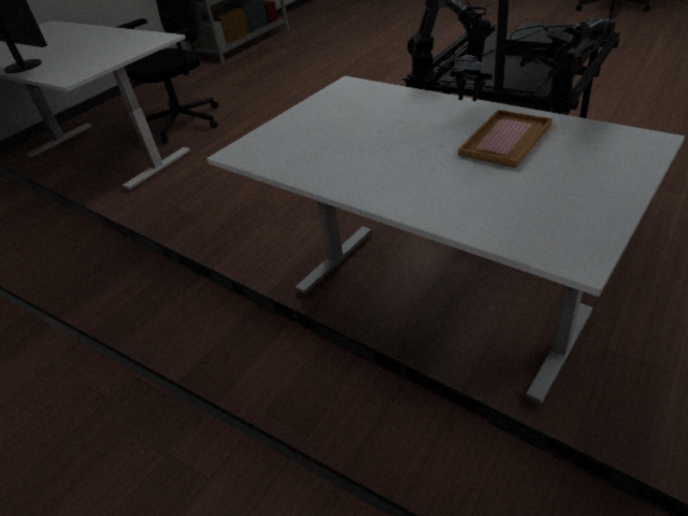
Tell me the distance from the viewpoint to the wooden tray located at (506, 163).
Close to 1.66 m.
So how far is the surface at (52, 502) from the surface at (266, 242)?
Estimated: 1.44 m.
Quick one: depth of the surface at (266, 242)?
I'd estimate 2.78 m.
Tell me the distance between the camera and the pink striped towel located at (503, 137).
1.78 m, roughly.
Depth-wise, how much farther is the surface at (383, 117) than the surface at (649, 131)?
My estimate is 0.32 m.
